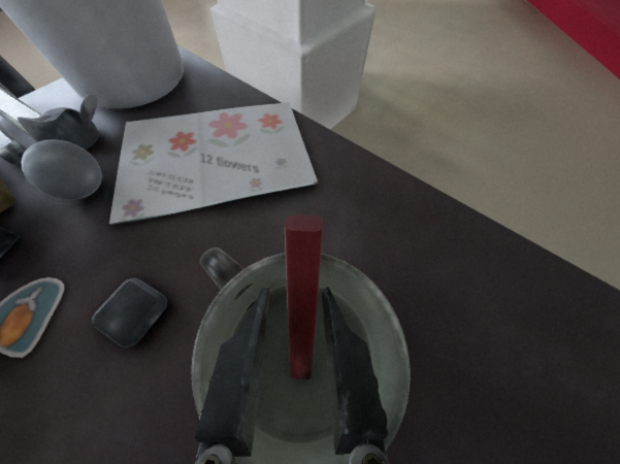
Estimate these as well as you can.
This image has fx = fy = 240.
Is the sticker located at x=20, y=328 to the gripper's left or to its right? left
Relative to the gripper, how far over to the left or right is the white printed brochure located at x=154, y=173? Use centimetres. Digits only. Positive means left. +15.8
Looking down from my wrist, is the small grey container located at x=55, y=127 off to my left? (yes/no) Yes.
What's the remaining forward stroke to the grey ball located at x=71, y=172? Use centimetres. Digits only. 13.4
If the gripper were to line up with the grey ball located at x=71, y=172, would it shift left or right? left
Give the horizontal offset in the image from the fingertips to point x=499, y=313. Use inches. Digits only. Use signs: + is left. -6.7
